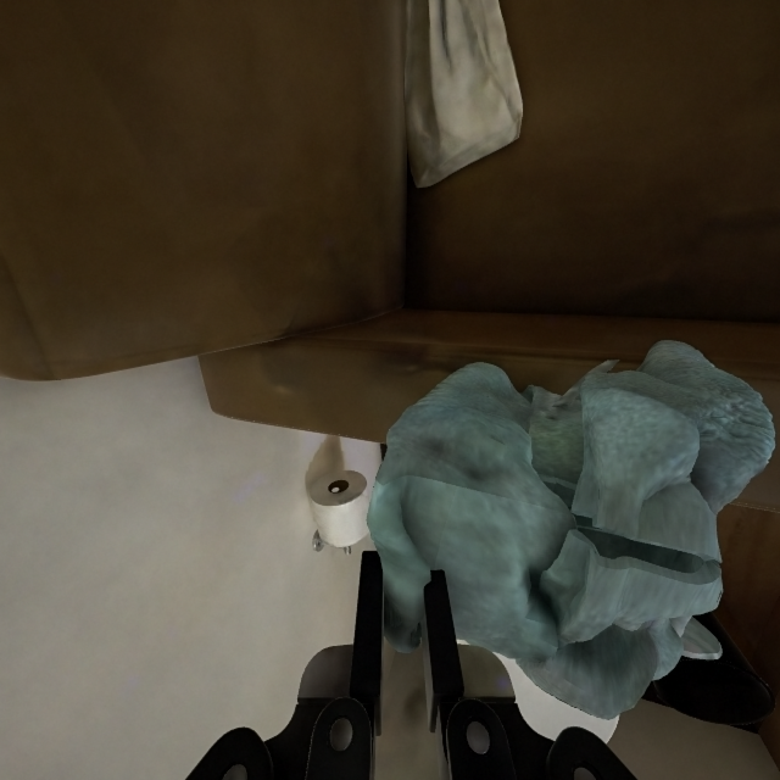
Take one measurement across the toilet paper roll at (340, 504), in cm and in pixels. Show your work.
Physical size ≈ 15.5 cm
Opposite edges: (334, 471), (349, 545)
Size in the image = sqrt((349 - 334)^2 + (545 - 471)^2) = 76 px
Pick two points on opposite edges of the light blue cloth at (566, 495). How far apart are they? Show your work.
Physical size ≈ 12.9 cm
Opposite edges: (522, 670), (600, 364)
Size in the image = sqrt((600 - 522)^2 + (670 - 364)^2) = 316 px
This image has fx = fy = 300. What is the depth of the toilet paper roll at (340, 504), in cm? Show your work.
Depth = focal length * physical size / size in the image = 300 * 15.5 / 76 = 61.2 cm
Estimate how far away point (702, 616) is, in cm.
84.5
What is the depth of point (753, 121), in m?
0.287
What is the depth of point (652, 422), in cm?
8.3
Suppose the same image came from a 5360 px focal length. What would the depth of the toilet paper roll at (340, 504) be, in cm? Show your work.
Depth = focal length * physical size / size in the image = 5360 * 15.5 / 76 = 1093.2 cm
